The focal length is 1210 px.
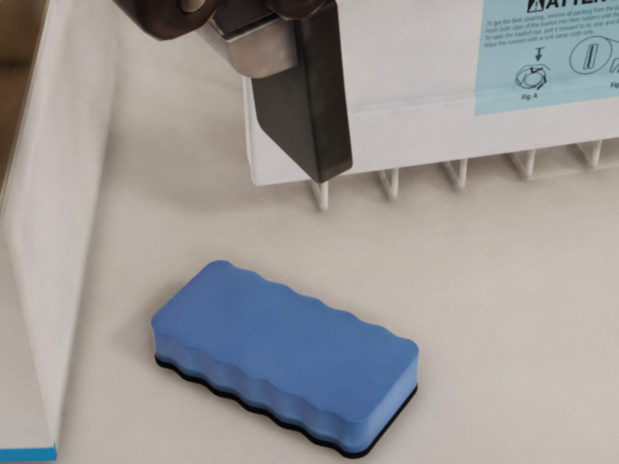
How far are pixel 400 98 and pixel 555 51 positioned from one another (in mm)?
73

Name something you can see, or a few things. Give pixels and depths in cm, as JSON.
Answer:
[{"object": "blue eraser", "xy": [298, 345], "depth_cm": 49.7}]

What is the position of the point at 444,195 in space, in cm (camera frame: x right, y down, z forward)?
(6.8, -1.8, 60.8)

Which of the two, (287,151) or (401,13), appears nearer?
(287,151)

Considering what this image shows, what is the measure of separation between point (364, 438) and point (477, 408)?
2.15 inches

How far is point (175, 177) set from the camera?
0.623 meters

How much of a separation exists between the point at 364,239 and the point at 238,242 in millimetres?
61

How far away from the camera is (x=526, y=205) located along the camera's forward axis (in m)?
0.601

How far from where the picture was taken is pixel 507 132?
57.1 centimetres

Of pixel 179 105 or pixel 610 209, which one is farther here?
pixel 179 105

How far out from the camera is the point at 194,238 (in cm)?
58.6

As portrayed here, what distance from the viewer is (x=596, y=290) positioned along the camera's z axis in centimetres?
55.3

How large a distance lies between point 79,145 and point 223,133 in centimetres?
11.2

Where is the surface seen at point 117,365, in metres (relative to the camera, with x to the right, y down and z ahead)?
(-0.083, 0.057, 0.521)

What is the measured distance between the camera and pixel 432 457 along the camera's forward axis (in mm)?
480

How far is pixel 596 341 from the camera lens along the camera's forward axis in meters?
0.528

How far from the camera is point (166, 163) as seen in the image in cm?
63.2
